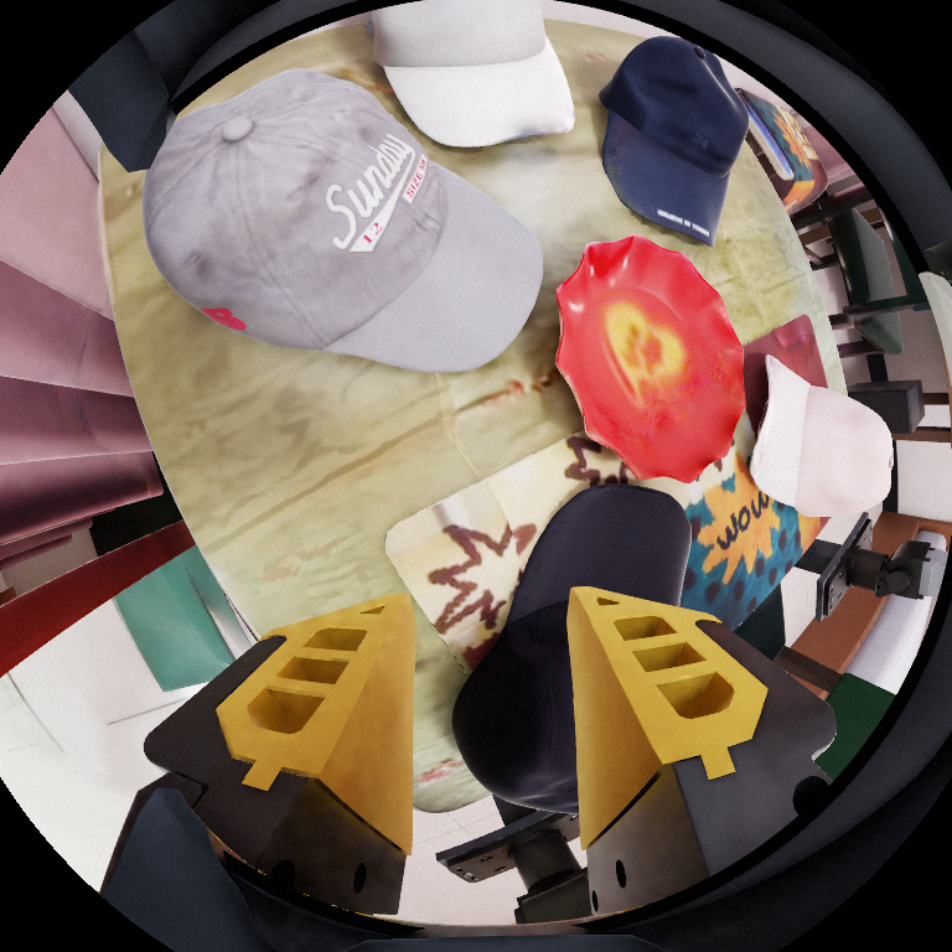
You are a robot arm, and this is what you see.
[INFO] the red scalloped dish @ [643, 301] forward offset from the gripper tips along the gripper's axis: 25.6 cm
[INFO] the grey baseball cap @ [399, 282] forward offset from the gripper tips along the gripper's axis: 16.0 cm
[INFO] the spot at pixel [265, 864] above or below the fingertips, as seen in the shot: below
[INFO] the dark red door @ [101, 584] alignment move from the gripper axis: left: 39.5 cm, down: 14.5 cm
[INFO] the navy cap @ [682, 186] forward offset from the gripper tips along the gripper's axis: 28.6 cm
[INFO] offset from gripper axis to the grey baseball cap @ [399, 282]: left: 5.0 cm, up: 8.0 cm
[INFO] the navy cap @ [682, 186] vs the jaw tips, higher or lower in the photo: higher
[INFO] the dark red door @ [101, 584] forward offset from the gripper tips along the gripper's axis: 10.4 cm
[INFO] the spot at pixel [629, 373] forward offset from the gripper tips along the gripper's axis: 22.5 cm
